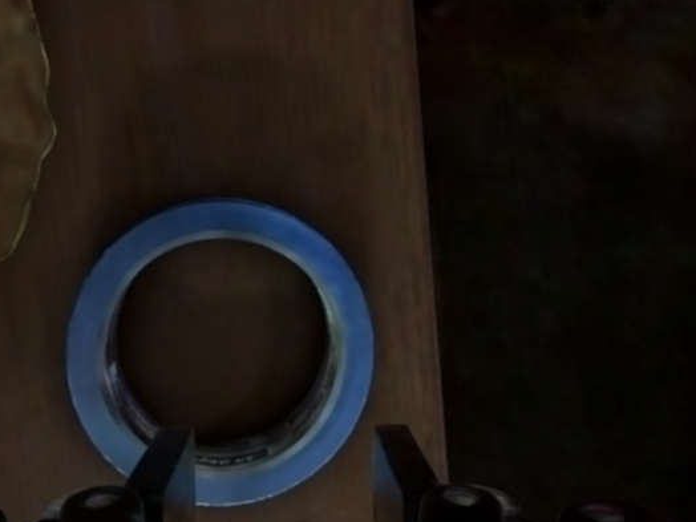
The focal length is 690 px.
Check if the spot at (622, 310) is closer to camera than the spot at (194, 52). Answer yes or no.
Answer:
no
Guess how far the spot at (485, 100) is from the lens. Use m.
Answer:
0.660 metres
Order the spot at (468, 397) and the spot at (282, 150) by distance to the camera: which is closest?
Answer:
the spot at (282, 150)
Is the separation between the spot at (518, 472) and the camera under 0.4 metres? Answer yes or no.
Answer:
no
